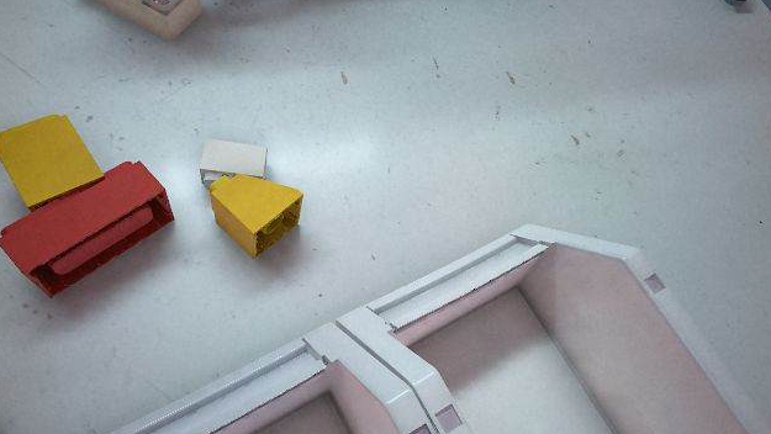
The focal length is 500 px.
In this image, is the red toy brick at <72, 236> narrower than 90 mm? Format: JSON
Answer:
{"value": true}
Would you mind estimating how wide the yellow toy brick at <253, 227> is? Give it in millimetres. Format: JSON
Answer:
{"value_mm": 43}
